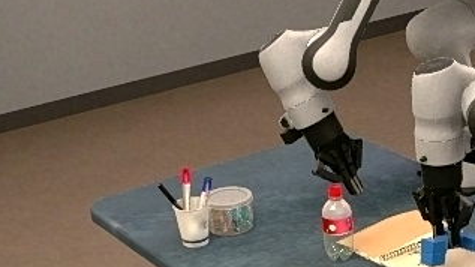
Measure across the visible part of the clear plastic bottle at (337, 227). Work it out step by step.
Real size ≈ 11.9 cm
Endpoints: (337, 196), (337, 258)
Size in pixels = 258 − 196 = 62 px
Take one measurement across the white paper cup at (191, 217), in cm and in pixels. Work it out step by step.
Real size ≈ 10.3 cm
Endpoints: (191, 196), (191, 247)
Size in pixels = 247 − 196 = 51 px
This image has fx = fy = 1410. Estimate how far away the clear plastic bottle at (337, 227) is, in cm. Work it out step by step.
Distance = focal length × real size / size in pixels = 1410 × 11.9 / 62 = 270.6 cm
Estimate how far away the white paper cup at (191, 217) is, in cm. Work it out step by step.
Distance = focal length × real size / size in pixels = 1410 × 10.3 / 51 = 284.8 cm
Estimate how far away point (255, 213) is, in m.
2.90
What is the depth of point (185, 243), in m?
2.77
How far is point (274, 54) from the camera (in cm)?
266.1
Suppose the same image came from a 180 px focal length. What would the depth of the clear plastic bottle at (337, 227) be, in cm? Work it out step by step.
Distance = focal length × real size / size in pixels = 180 × 11.9 / 62 = 34.5 cm
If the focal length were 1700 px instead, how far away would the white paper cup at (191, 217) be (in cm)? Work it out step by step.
Distance = focal length × real size / size in pixels = 1700 × 10.3 / 51 = 343.3 cm
